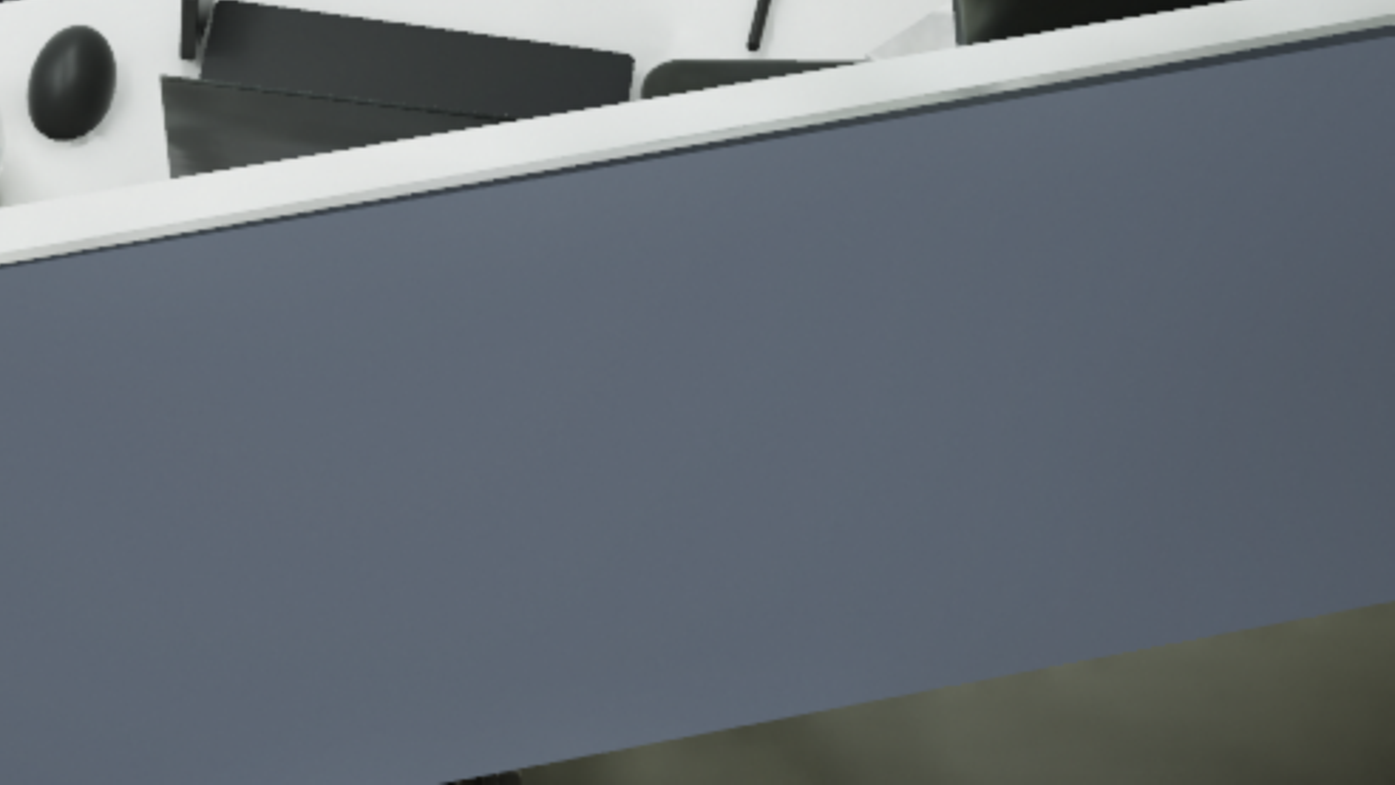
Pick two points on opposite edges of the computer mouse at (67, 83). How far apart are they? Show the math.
True size ≈ 6.3 cm
Opposite edges: (28, 83), (116, 83)
Size in the image = 116 - 28 = 88 px
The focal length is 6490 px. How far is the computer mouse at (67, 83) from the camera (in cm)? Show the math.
Distance = focal length * true size / size in the image = 6490 * 6.3 / 88 = 464.6 cm
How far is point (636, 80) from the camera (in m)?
4.635
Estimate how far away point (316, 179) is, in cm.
375.6
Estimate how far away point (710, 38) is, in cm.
467.1
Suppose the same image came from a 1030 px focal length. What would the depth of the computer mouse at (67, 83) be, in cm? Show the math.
Distance = focal length * true size / size in the image = 1030 * 6.3 / 88 = 73.7 cm
